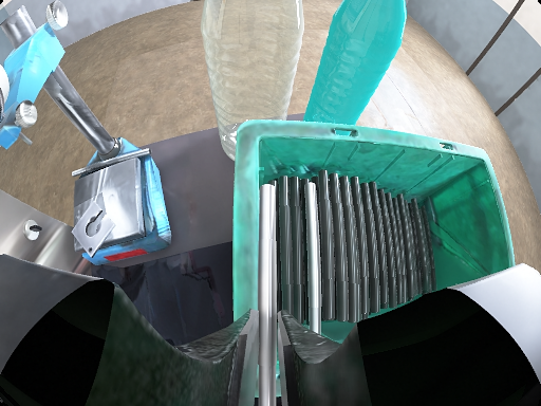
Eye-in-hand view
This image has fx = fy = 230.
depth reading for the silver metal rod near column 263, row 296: 4.5 inches.
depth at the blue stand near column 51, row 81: 5.3 inches.
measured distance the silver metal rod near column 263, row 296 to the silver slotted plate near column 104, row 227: 8.9 inches.
